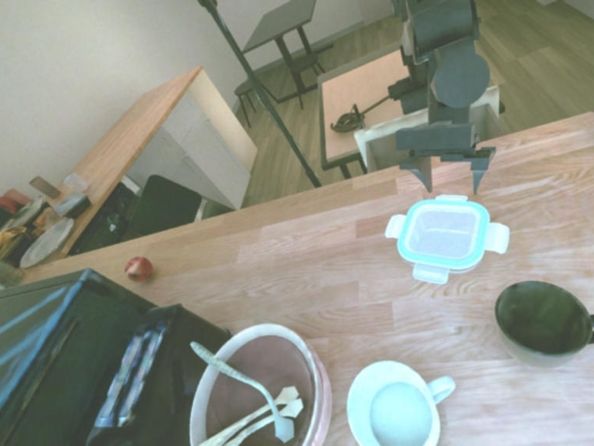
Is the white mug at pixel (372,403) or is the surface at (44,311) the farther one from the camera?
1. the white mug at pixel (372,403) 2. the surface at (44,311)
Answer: 2. the surface at (44,311)
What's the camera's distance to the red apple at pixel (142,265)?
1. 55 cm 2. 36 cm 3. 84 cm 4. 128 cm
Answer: 3. 84 cm
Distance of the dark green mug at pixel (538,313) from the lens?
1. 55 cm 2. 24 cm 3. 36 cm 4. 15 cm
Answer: 3. 36 cm
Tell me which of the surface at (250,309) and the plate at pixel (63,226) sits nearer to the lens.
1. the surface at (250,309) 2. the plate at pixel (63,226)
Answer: 1. the surface at (250,309)
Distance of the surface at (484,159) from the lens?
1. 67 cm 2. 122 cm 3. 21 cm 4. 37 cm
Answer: 4. 37 cm
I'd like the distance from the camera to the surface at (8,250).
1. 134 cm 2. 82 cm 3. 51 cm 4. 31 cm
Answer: 1. 134 cm
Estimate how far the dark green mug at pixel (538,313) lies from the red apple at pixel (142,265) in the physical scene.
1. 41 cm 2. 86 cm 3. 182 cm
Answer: 2. 86 cm
